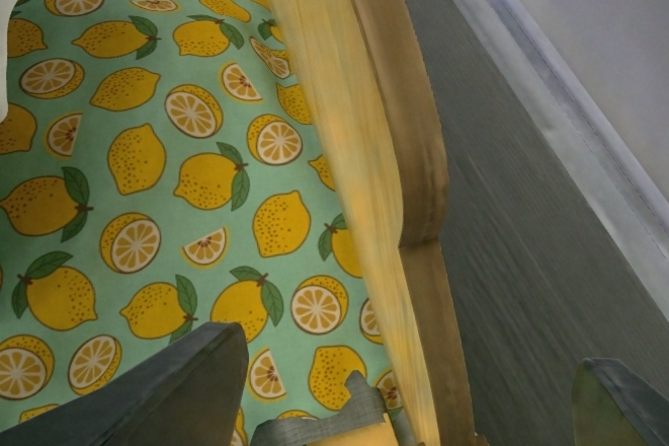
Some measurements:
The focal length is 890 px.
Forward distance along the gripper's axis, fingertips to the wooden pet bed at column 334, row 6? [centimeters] 7.3 cm.
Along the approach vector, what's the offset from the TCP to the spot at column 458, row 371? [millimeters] Around 35 mm forward.
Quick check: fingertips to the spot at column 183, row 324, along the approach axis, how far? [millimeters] Approximately 89 mm.
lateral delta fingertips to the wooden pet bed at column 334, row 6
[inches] Estimate: 0.8 in left.
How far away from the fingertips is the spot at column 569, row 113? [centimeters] approx 39.6 cm
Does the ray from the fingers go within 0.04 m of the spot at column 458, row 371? No.
